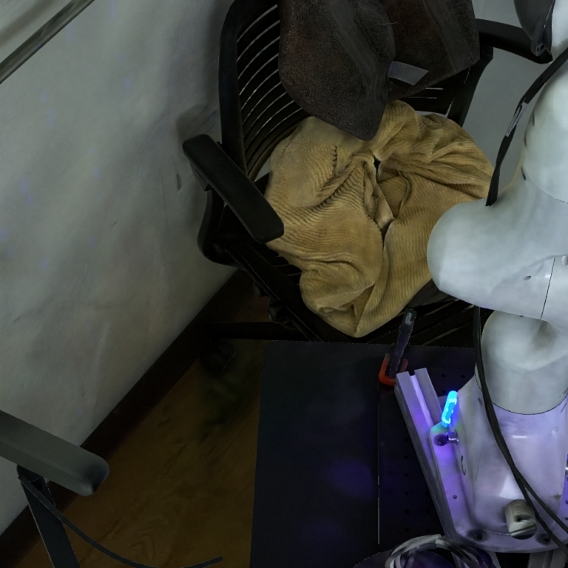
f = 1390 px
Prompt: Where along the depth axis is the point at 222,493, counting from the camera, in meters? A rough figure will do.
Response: 2.6 meters

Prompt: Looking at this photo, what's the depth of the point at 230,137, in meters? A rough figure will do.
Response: 2.1 meters

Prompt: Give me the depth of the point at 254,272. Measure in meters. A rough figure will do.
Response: 2.3 meters

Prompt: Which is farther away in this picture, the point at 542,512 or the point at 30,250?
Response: the point at 30,250

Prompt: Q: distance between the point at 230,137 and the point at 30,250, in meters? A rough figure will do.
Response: 0.3 meters

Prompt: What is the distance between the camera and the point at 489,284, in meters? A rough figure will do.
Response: 1.4 meters

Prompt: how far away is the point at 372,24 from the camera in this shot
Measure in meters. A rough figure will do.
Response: 2.1 meters

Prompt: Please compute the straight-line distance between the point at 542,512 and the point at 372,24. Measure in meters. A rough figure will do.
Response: 0.9 meters

